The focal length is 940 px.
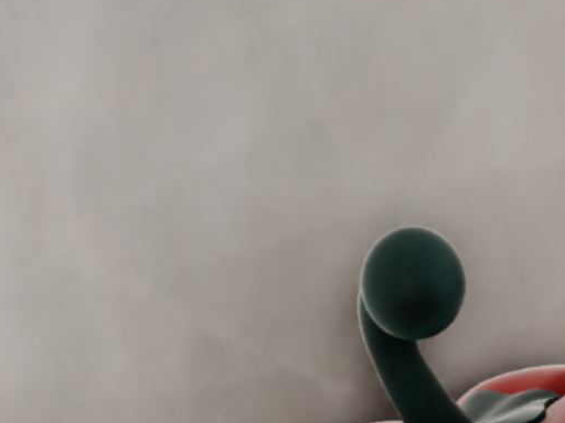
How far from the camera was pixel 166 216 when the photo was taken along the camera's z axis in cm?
13.9

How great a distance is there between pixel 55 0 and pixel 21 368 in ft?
0.175

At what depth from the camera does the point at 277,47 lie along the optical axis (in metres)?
0.136

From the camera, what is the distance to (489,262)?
13.2 cm

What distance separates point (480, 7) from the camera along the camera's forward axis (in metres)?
0.132

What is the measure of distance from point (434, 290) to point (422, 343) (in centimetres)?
4.6

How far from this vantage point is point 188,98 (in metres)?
0.138

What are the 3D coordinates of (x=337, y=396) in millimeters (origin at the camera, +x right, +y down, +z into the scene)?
(8, 26, 135)

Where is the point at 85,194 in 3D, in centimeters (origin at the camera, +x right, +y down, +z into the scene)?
(-2.8, -0.3, 14.0)

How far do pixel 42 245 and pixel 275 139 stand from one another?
3.7 centimetres

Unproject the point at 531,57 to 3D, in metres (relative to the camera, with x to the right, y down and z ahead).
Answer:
(0.036, -0.022, 0.131)

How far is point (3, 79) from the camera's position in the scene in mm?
143

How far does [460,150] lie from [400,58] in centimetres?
1.6

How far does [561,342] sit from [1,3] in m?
0.095

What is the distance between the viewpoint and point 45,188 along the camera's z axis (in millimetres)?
141

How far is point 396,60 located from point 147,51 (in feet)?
0.119

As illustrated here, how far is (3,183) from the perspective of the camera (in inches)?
5.60

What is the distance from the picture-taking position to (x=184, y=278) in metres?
0.138
